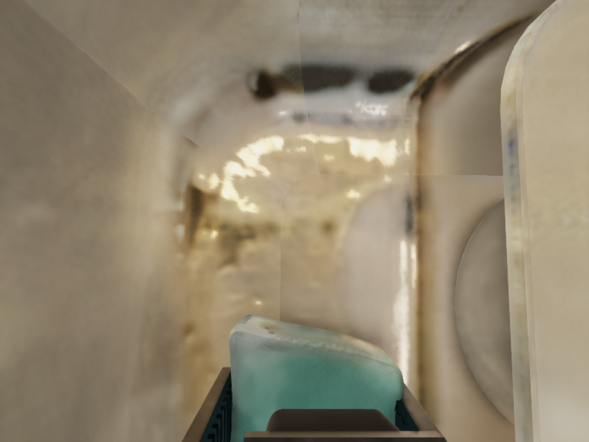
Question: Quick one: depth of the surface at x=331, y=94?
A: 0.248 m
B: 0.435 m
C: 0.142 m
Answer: C

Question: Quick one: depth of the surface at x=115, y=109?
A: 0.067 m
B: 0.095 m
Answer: B

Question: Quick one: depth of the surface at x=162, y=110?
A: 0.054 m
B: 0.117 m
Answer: B

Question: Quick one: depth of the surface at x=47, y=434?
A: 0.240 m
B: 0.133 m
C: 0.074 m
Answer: C

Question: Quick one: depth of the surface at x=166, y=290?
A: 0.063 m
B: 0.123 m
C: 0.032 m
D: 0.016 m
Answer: B

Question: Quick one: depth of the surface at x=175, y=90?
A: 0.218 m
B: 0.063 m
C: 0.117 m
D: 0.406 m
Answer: C

